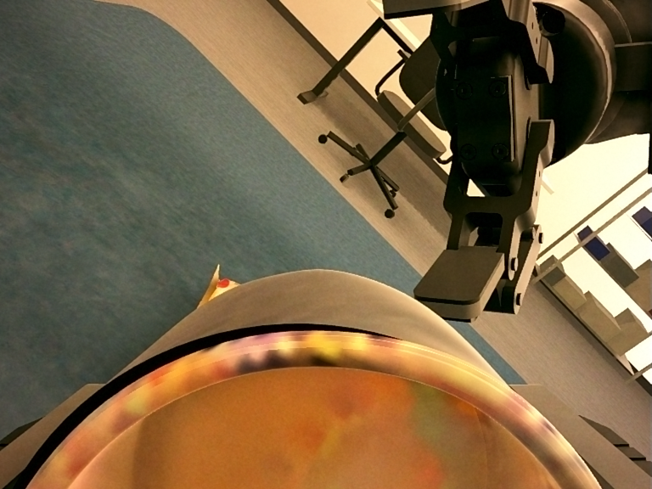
camera depth of the spot at pixel (x=36, y=310) - 31.2 cm
distance from camera to the spot at pixel (x=467, y=129) - 23.6 cm
depth reading for the spot at pixel (x=395, y=263) - 75.4 cm
further back: the spot at pixel (x=295, y=299) or the spot at pixel (x=568, y=68) - the spot at pixel (x=568, y=68)
the spot at pixel (x=365, y=389) to the spot at pixel (x=36, y=310) dist - 26.9 cm
the spot at pixel (x=365, y=389) distance to camera - 8.8 cm
